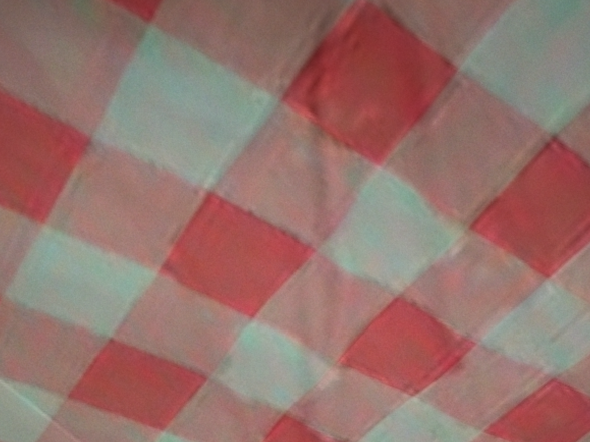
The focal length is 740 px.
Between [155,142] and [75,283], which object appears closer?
[155,142]

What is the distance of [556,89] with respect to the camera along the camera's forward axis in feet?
0.537

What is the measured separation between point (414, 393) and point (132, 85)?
129mm

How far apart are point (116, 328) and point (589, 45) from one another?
14.0 centimetres

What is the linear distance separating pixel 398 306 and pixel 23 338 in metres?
0.105

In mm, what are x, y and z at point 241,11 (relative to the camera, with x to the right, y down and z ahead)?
(-11, -43, 150)

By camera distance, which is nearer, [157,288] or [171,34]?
[171,34]

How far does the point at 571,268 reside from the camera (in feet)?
0.647

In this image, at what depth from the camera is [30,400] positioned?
0.224 metres

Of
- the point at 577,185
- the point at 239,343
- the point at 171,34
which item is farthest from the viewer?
the point at 239,343

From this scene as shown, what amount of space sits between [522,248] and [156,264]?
0.312ft

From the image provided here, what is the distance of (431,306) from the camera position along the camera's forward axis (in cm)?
20.5

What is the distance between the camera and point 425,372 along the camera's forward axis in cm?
22.2

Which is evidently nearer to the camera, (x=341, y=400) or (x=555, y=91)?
(x=555, y=91)

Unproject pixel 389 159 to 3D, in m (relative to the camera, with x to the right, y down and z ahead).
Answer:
(0.022, -0.015, 0.174)

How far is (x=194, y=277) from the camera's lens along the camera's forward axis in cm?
19.5

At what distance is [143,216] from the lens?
18.2 cm

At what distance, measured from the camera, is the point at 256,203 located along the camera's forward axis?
0.592 ft

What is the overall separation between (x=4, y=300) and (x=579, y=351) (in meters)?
0.164

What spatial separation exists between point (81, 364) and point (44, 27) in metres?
0.104

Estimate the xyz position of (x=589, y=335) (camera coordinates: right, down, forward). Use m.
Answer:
(0.085, 0.033, 0.214)

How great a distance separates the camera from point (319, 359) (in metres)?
0.216

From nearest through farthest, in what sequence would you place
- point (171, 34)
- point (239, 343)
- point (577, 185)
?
point (171, 34), point (577, 185), point (239, 343)
